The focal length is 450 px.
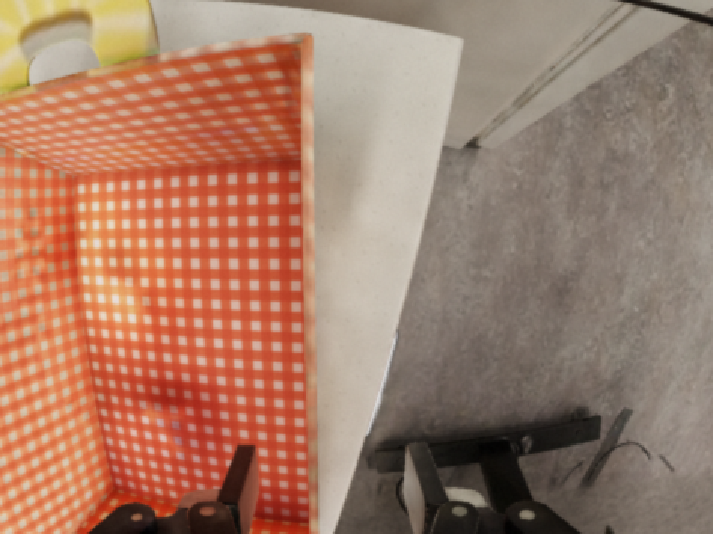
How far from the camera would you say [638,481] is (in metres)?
1.128

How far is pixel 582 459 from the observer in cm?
113.2

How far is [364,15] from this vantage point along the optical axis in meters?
0.362

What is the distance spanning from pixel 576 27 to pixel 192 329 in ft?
1.096

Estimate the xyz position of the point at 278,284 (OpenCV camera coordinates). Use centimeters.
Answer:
(-3.9, 0.9, 22.4)

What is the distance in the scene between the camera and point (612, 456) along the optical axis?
3.684 feet

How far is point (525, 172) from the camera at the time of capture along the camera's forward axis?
3.421ft

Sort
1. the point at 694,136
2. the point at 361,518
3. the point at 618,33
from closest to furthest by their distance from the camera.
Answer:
the point at 618,33 < the point at 694,136 < the point at 361,518

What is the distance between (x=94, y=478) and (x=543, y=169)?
1084 millimetres

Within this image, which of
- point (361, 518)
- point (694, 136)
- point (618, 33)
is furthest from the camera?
point (361, 518)

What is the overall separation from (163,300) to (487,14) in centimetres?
30.6

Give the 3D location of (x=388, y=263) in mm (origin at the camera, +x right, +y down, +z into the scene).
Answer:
(15, -2, 222)

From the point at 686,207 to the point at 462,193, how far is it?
653 millimetres

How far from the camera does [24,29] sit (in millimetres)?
112

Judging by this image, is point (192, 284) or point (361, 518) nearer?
point (192, 284)

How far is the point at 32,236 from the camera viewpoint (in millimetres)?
199

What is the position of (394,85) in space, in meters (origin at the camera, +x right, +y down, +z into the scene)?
(0.019, -0.089, 0.210)

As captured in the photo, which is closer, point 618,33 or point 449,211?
point 618,33

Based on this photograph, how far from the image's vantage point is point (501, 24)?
0.316m

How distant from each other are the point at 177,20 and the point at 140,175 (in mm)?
91

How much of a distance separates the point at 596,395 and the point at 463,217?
0.624 m

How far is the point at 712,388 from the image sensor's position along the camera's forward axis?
3.501ft

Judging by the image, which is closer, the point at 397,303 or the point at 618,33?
the point at 397,303
